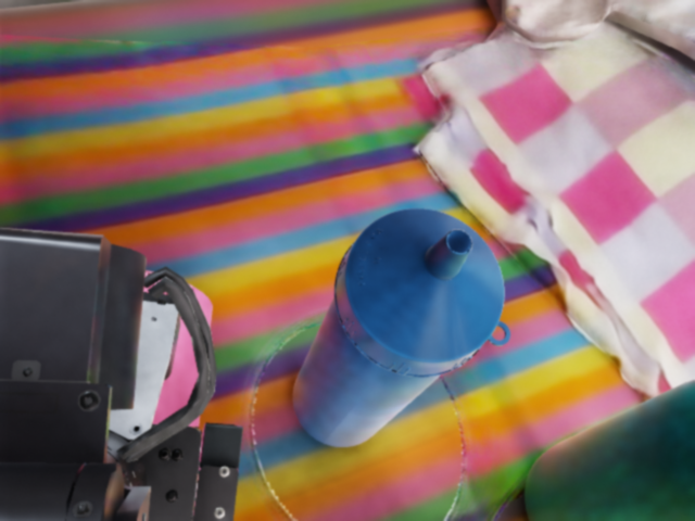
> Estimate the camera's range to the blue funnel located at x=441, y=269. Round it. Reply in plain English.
It's 29 centimeters away.
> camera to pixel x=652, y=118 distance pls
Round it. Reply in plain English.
Looks like 64 centimeters.
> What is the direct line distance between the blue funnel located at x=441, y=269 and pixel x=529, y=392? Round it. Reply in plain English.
approx 30 centimeters
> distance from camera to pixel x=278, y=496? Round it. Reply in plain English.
47 centimeters or so.
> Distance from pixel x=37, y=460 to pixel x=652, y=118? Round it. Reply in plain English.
~62 centimeters
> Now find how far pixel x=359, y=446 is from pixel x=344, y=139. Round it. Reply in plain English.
That's roughly 29 centimeters.
